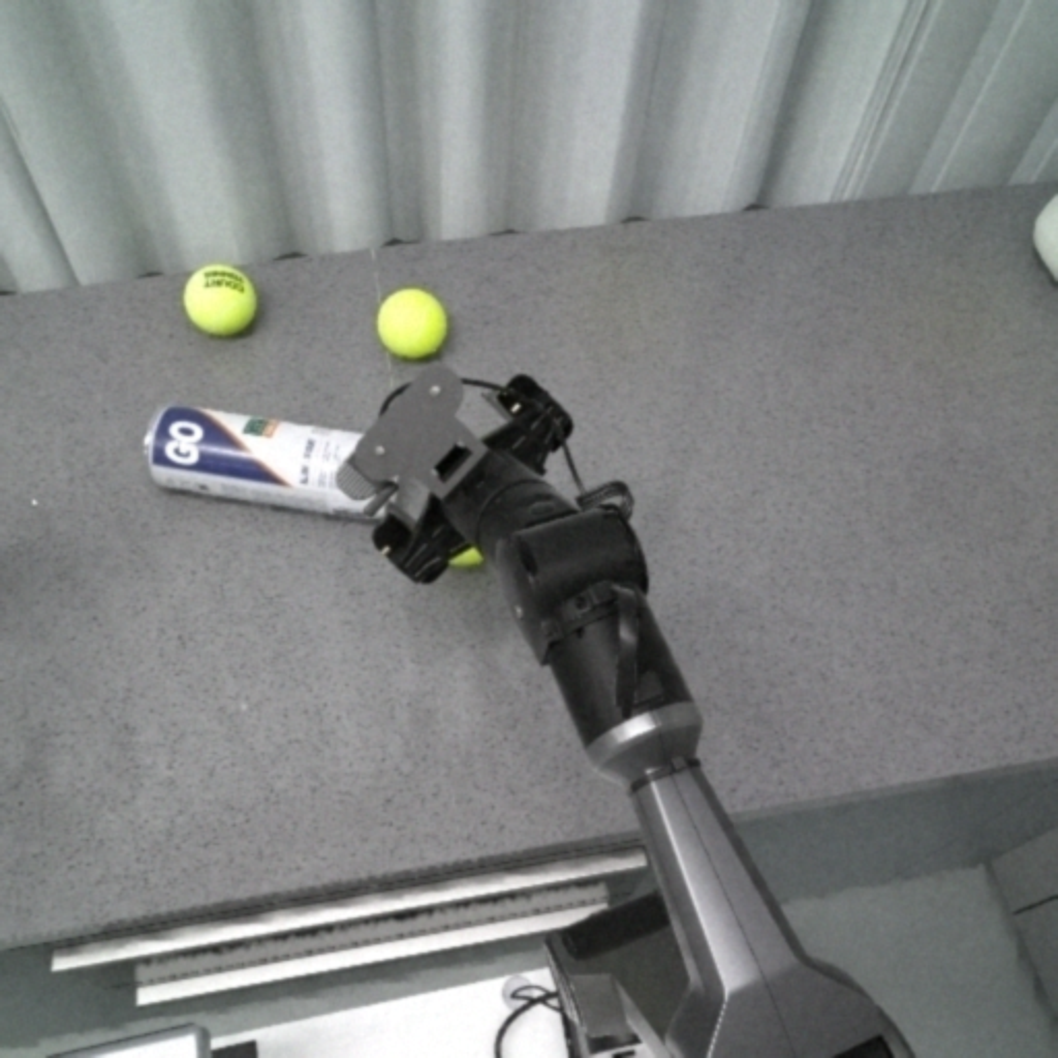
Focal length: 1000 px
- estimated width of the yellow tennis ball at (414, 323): 6.5cm
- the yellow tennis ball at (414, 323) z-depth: 95.8cm
